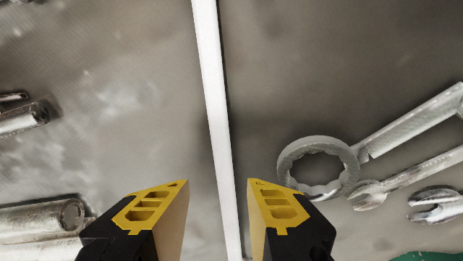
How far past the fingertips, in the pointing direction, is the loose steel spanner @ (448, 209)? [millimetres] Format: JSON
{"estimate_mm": 44}

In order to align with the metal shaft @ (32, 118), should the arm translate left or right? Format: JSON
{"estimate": "left"}

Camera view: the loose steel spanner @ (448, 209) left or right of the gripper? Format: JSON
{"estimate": "right"}

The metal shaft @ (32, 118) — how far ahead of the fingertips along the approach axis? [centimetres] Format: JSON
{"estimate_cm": 3.7}

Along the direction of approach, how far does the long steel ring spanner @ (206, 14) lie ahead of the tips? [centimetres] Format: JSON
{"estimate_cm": 4.9}

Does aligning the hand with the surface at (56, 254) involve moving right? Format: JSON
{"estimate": false}

